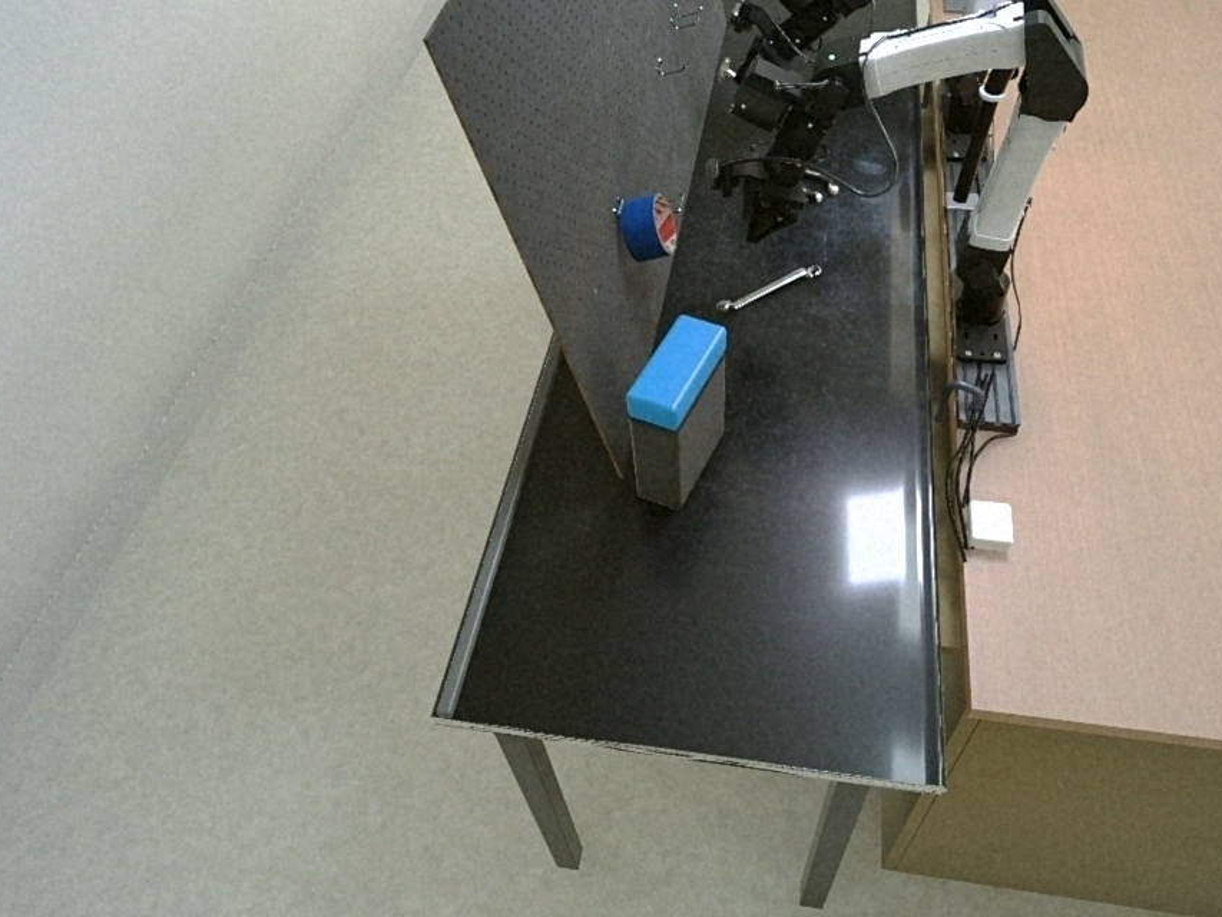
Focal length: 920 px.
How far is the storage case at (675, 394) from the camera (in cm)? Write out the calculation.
Actual size ≈ 23.9 cm
Opposite edges: (673, 508), (678, 318)
Size in pixels = sqrt((678 - 673)^2 + (508 - 318)^2) = 190 px
Depth = focal length * actual size / size in pixels = 920 * 23.9 / 190 = 115.7 cm
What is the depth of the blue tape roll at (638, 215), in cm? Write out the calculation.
Actual size ≈ 8.3 cm
Opposite edges: (641, 197), (656, 259)
Size in pixels = sqrt((656 - 641)^2 + (259 - 197)^2) = 64 px
Depth = focal length * actual size / size in pixels = 920 * 8.3 / 64 = 119.3 cm
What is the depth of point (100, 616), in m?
2.017
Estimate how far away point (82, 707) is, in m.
1.886
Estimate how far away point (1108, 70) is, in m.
1.807
